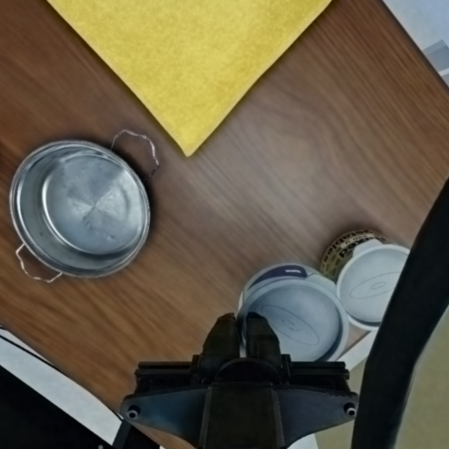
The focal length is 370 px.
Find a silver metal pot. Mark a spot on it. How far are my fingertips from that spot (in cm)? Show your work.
Where the fingertips would meet: pixel (241, 330), depth ≈ 21.6 cm
Silver metal pot: pixel (90, 222), depth ≈ 29.6 cm
Ahead = object depth - fingertip depth = 29.6 - 21.6 = 8.0 cm
Right of the fingertips ≈ -12.0 cm
Down from the fingertips ≈ -7.1 cm
Distance = sqrt(ahead^2 + right^2 + down^2) = sqrt(8.0^2 + (-12.0)^2 + (-7.1)^2) = 16.1 cm
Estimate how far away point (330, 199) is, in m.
0.296
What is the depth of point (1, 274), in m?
0.308
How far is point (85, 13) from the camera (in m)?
0.249
